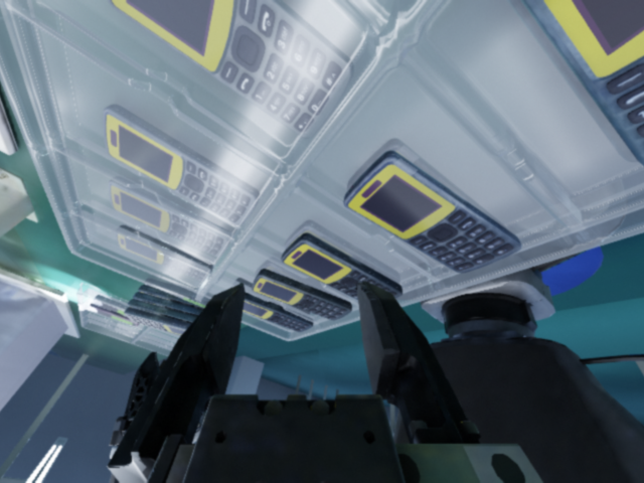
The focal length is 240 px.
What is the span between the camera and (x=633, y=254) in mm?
1171

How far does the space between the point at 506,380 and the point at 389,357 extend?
0.20 metres

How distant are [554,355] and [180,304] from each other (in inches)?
18.23

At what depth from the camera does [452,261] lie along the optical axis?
0.20m

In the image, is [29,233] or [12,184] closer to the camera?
[12,184]

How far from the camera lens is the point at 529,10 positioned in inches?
3.65

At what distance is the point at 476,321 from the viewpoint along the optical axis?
0.29 meters

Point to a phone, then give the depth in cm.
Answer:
(424, 217), 16.7 cm

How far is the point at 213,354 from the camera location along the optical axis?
8.1cm

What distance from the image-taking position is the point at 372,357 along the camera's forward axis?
9.4cm

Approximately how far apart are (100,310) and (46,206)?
16.87 inches

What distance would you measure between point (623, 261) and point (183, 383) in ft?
5.94

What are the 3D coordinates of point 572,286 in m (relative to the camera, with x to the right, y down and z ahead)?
(0.640, 0.115, 0.677)

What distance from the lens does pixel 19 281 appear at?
0.52 meters

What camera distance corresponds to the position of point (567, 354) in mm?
215

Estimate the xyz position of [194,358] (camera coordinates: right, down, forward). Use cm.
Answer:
(-4.1, 3.7, 7.5)

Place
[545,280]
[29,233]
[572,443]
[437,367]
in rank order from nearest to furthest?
[437,367], [572,443], [29,233], [545,280]

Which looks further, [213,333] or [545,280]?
[545,280]
